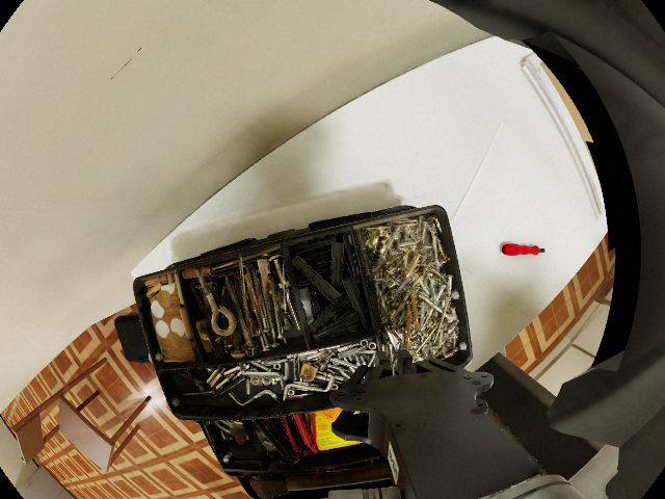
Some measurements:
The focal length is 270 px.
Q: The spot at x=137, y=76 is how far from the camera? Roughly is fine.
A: 0.12 m
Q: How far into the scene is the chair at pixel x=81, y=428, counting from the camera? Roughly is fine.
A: 0.72 m
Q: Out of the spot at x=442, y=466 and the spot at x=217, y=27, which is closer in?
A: the spot at x=442, y=466
